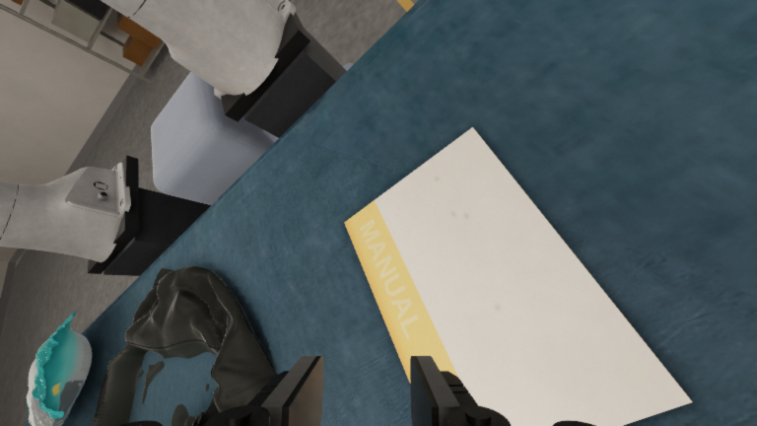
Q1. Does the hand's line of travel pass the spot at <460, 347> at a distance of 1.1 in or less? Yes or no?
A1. no

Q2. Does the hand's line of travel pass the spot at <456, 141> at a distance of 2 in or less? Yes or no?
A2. no

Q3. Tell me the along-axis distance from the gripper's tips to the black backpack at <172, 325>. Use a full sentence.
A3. The forward distance from the fingertips along the approach axis to the black backpack at <172, 325> is 11.4 in.

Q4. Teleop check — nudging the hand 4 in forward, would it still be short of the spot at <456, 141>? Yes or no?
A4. yes

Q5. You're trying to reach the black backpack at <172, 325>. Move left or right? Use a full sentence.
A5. The black backpack at <172, 325> lies to the gripper's left.

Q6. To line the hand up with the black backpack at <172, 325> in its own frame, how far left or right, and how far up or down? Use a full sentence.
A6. Aligning the claw with the black backpack at <172, 325> in the end effector's frame takes 10.2 in to the left and 1.8 in down.

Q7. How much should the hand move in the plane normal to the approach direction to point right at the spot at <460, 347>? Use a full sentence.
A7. Aligning the claw with the spot at <460, 347> in the gripper frame takes 2.5 in to the right and 0.8 in down.

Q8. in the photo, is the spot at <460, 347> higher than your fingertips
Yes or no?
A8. Yes.

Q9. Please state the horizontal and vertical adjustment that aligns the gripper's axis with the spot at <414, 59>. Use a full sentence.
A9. The sideways and vertical offset from the gripper's axis to the spot at <414, 59> is 1.6 in to the right and 9.5 in up.

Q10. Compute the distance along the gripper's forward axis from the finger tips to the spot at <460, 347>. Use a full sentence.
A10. Ignoring sideways offset, the spot at <460, 347> is ahead of the fingertips along the gripper's axis by 4.6 in.

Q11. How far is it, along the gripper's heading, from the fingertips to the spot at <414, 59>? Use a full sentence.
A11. Along the gripper's pointing direction, the spot at <414, 59> lies ahead of the fingertips by 6.7 in.

